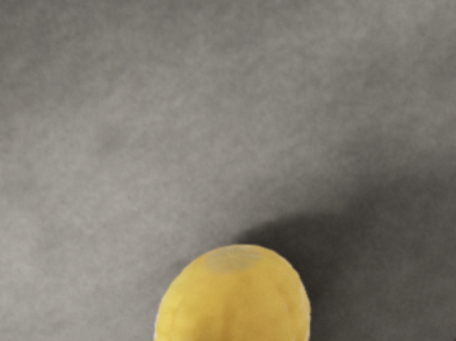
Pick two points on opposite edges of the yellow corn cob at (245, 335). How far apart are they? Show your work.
Physical size ~ 3.9 cm
Edges: (155, 335), (309, 335)
Apparent size = 309 - 155 = 154 px
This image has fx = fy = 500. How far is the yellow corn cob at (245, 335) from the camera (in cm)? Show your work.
Depth = focal length * physical size / apparent size = 500 * 3.9 / 154 = 12.7 cm
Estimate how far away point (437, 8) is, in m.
0.148
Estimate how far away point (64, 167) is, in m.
0.158
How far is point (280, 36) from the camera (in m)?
0.149
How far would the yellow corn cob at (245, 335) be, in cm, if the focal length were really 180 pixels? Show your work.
Depth = focal length * physical size / apparent size = 180 * 3.9 / 154 = 4.6 cm
